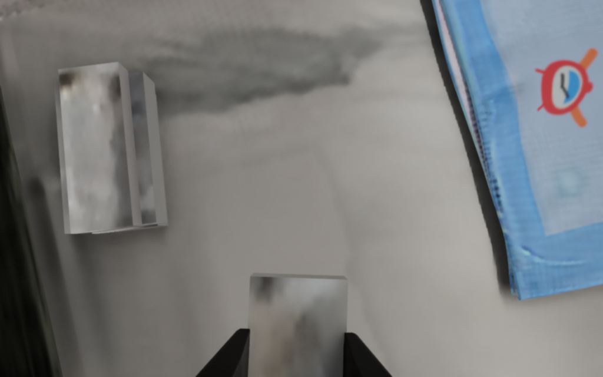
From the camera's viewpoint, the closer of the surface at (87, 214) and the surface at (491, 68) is the surface at (87, 214).
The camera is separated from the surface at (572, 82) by 235 millimetres.
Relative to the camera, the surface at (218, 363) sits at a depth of 85 millimetres.
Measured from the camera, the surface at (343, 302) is 108 millimetres away.
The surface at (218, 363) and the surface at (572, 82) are 242 millimetres apart.
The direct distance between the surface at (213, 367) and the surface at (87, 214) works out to 143 millimetres.
